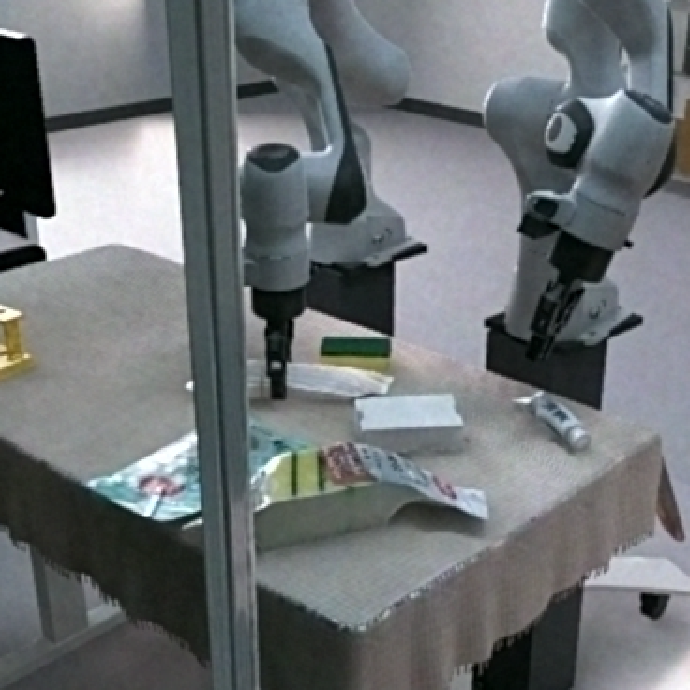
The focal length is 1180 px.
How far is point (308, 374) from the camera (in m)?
1.675
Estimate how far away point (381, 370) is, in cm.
176.2
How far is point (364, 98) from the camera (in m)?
2.038
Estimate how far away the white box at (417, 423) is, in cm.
154.8
